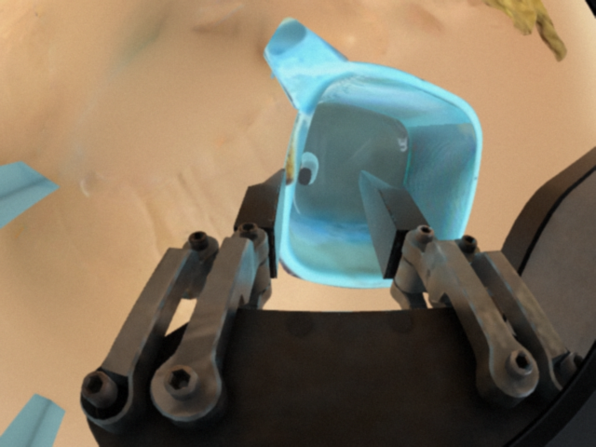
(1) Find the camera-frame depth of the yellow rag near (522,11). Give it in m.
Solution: Roughly 0.243 meters from the viewpoint.
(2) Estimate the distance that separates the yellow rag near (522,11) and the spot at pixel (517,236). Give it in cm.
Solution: 34.5 centimeters
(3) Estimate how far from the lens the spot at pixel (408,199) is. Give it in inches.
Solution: Roughly 3.7 inches.
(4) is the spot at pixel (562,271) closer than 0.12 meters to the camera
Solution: No
